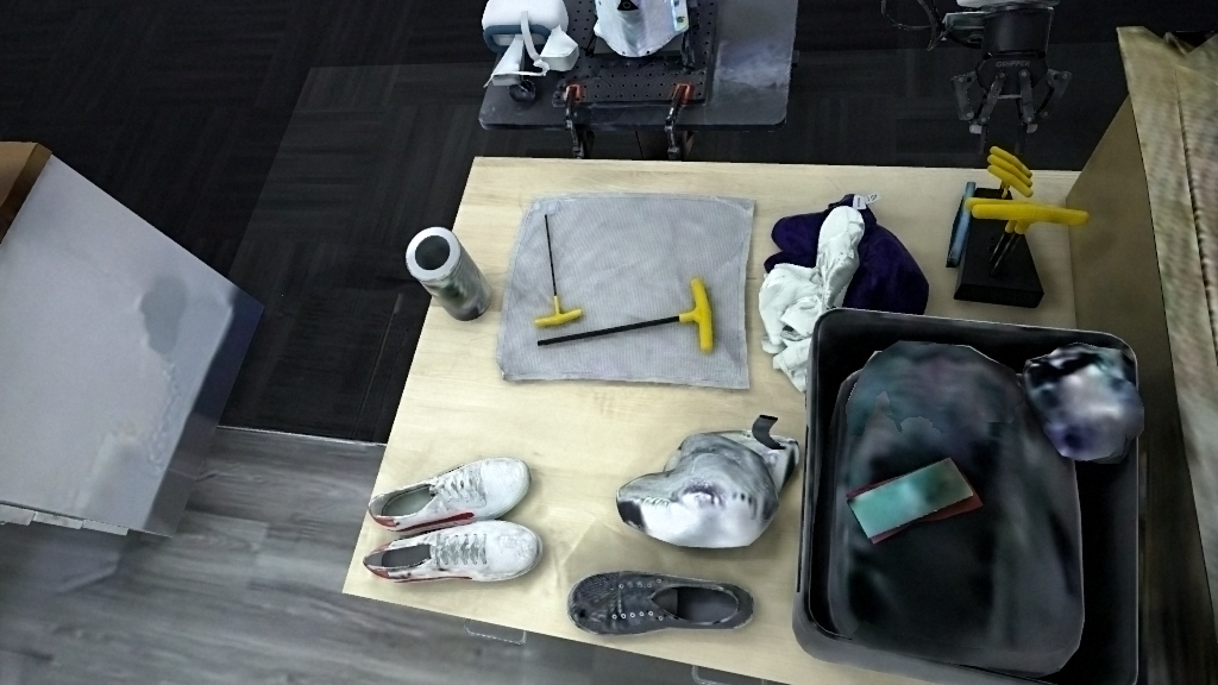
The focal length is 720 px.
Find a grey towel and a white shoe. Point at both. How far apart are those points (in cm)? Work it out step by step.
Grey towel: at (614, 275), depth ≈ 121.9 cm
White shoe: at (503, 559), depth ≈ 102.6 cm
Difference in the image plane ≈ 45.0 cm
Depth difference = 121.9 - 102.6 = 19.3 cm
Total distance = √(difference in the image plane² + depth difference²) = √(45.0² + 19.3²) = 49.0 cm
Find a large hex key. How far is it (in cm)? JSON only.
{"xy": [1042, 213], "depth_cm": 89.5}
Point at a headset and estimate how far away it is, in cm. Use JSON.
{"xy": [513, 36], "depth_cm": 147.3}
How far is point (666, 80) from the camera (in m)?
1.390
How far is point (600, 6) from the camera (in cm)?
135.6
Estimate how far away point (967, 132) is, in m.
2.186
